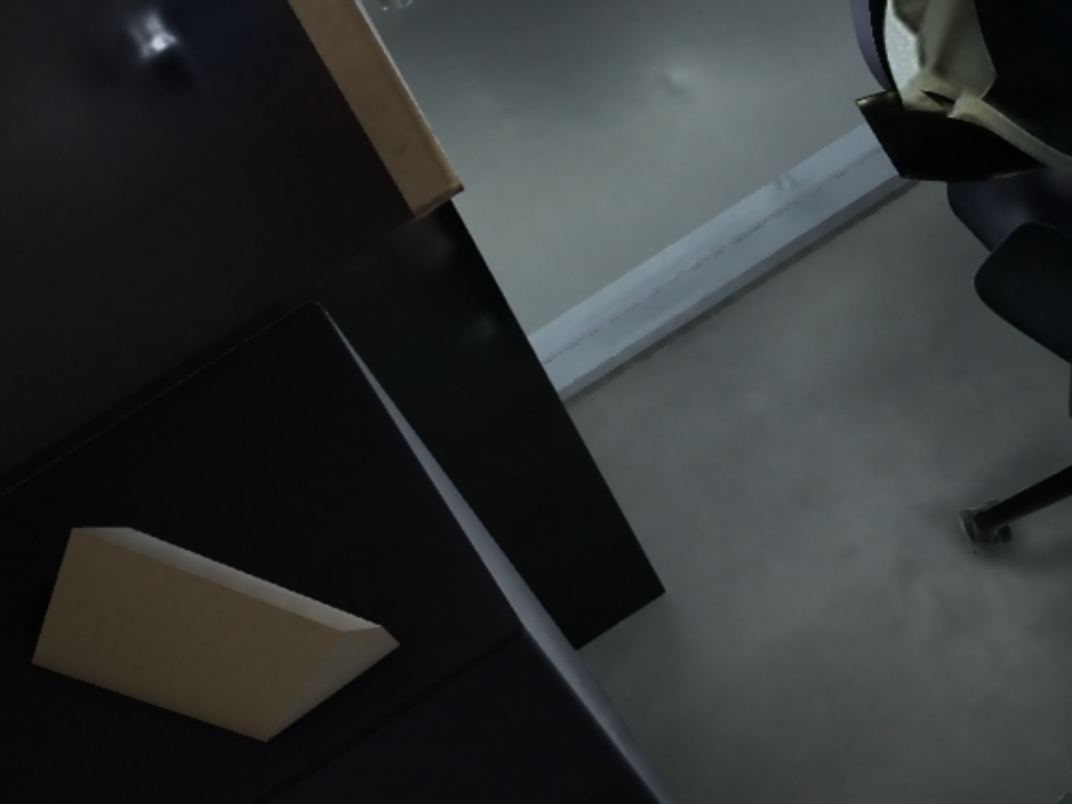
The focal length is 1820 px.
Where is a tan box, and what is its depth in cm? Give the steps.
Position in the image: (150, 614)
Edges: (54, 587), (346, 684)
Apparent size = √((346 - 54)² + (684 - 587)²) = 308 px
True size ≈ 20.9 cm
Distance = focal length × true size / apparent size = 1820 × 20.9 / 308 = 123.5 cm
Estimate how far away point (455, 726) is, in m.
1.29
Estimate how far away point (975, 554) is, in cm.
218.4
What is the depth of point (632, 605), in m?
2.25
